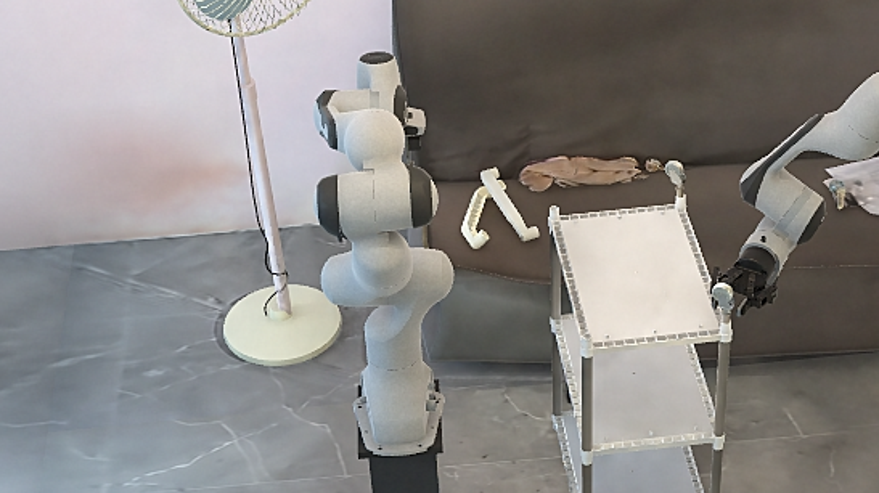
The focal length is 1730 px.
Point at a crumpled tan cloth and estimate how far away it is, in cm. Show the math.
Pixel: (539, 175)
Opposite edges: (519, 177), (639, 165)
Span in the image = √((639 - 519)² + (177 - 165)²) = 121 px
True span ≈ 31.2 cm
Distance = focal length · true span / span in the image = 1730 · 31.2 / 121 = 446.1 cm
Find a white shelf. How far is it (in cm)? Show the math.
Pixel: (651, 296)
Opposite edges: (565, 282), (705, 266)
Span in the image = √((705 - 565)² + (282 - 266)²) = 141 px
True span ≈ 29.3 cm
Distance = focal length · true span / span in the image = 1730 · 29.3 / 141 = 359.5 cm
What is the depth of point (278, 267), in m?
4.300
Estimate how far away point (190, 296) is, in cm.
455.5
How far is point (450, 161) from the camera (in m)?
4.371
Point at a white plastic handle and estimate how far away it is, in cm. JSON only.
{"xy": [489, 179], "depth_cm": 426.3}
